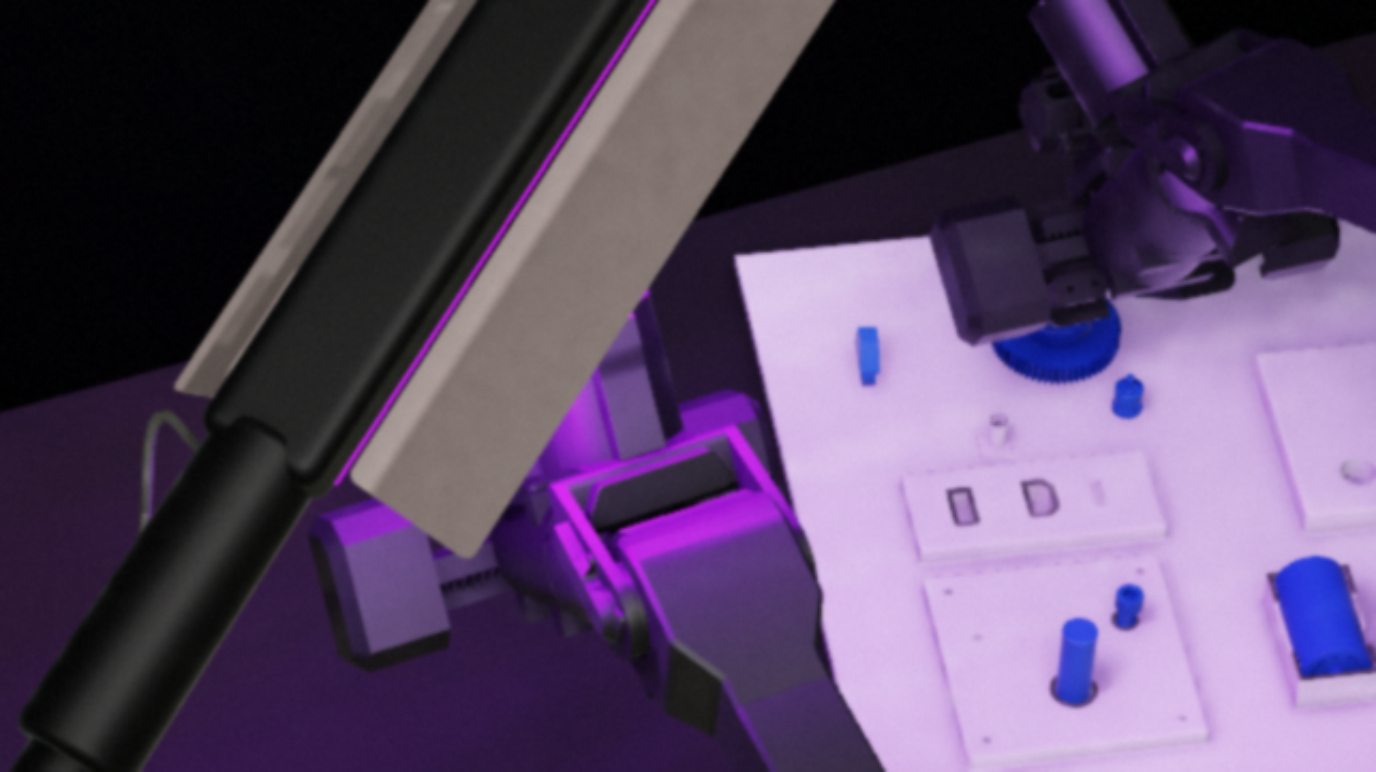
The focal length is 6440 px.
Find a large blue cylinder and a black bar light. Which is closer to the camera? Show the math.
Large blue cylinder: at (1332, 649), depth ≈ 290.3 cm
Black bar light: at (247, 477), depth ≈ 223.9 cm
Depths: 223.9 < 290.3
Answer: black bar light
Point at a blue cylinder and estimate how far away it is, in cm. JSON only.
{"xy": [1071, 685], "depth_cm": 289.7}
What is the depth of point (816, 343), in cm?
306.9
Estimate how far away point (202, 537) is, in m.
2.23
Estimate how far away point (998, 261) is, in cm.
294.0
